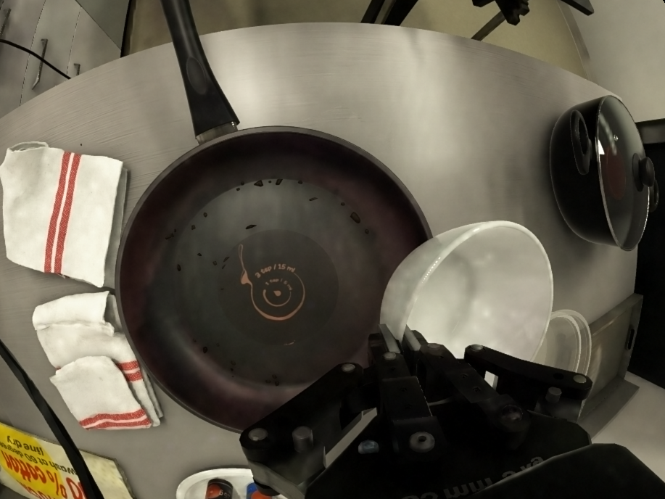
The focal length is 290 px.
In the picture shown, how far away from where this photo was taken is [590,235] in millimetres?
328

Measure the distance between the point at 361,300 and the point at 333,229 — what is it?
0.279 ft

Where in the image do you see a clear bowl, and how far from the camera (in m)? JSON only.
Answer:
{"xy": [582, 323], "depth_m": 0.327}

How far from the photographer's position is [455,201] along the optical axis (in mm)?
334

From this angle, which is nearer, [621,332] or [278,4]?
[621,332]

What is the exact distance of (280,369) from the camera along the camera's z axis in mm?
311

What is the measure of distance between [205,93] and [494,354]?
0.270 m

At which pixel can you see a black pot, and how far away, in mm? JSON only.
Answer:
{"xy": [580, 210], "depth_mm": 316}

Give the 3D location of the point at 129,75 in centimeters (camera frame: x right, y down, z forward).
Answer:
(-23.7, -20.8, 24.1)

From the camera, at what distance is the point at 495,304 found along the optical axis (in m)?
0.207

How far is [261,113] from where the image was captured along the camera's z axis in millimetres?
280

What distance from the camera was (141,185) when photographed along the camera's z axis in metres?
0.263

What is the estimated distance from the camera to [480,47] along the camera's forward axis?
32.1 centimetres

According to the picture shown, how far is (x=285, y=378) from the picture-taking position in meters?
0.314

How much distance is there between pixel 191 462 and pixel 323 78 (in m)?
0.533

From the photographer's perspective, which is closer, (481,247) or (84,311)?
(481,247)

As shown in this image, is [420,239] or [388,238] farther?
[388,238]

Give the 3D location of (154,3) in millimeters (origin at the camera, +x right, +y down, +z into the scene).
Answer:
(-914, -1288, 926)

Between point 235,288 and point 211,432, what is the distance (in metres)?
0.208
